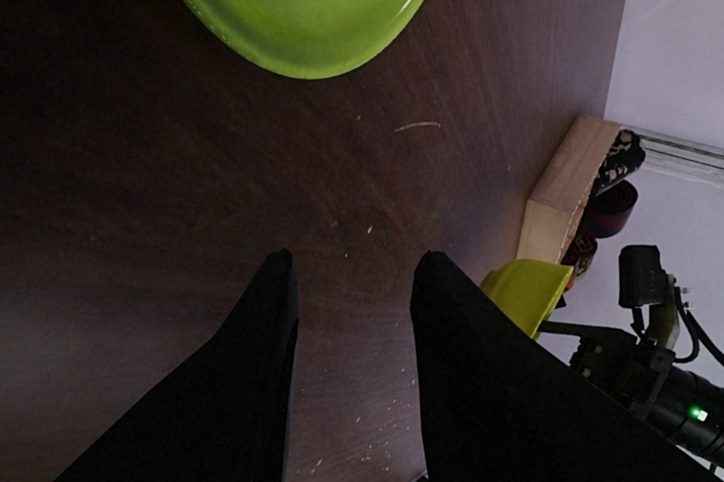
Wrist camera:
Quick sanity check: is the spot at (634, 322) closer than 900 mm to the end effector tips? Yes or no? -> yes
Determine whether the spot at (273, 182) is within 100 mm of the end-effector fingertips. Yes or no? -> yes
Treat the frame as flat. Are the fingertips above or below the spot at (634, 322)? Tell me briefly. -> The fingertips appear above the spot at (634, 322) in the frame.
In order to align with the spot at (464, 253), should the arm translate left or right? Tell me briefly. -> My answer: right.
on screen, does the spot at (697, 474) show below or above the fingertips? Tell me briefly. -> The spot at (697, 474) appears below the fingertips in the photo.
